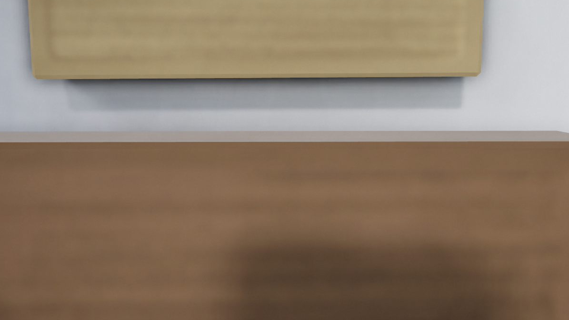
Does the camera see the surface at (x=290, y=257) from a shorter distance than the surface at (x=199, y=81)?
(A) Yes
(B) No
A
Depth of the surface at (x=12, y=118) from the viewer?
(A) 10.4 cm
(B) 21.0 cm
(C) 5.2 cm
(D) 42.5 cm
A
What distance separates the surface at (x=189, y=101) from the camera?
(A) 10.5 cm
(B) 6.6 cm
A
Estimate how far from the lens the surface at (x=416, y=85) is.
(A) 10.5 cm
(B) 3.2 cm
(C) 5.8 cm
A
